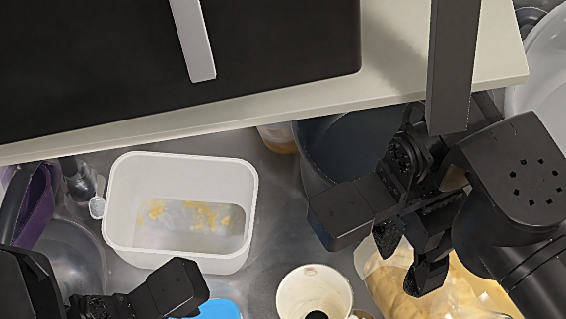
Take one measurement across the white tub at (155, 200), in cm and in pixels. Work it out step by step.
Actual size ≈ 18.6 cm
Edge pixels: (104, 206), (254, 218)
Size in pixels = √((254 − 104)² + (218 − 206)²) = 150 px
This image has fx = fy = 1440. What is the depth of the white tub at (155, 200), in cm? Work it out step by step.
Distance from the camera = focal length × actual size / size in pixels = 1440 × 18.6 / 150 = 178.6 cm
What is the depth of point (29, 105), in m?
1.056
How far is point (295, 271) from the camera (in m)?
1.615
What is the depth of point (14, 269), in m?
1.324
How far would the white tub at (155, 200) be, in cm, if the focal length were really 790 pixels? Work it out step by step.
Distance from the camera = focal length × actual size / size in pixels = 790 × 18.6 / 150 = 98.0 cm
